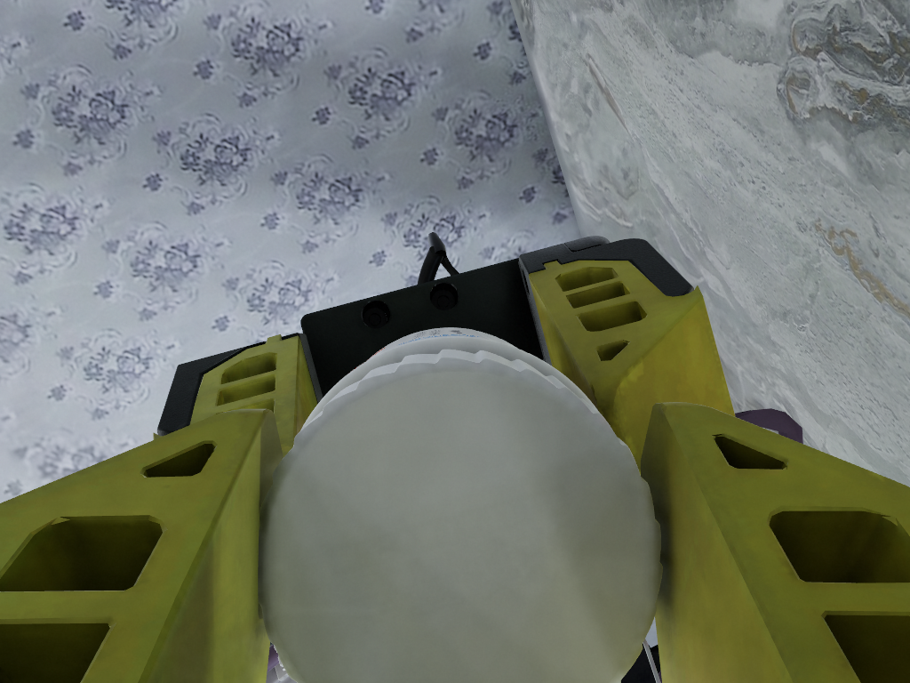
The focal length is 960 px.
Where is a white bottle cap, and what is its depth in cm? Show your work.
Position in the image: (397, 536)
Edge pixels: (259, 516), (654, 516)
Span in pixels = 654 − 259 = 395 px
Physical span ≈ 3.9 cm
Distance from the camera = focal length × physical span ÷ span in pixels = 960 × 3.9 ÷ 395 = 9.5 cm
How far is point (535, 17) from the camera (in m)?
0.61
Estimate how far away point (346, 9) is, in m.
0.68
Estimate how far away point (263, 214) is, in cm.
71.0
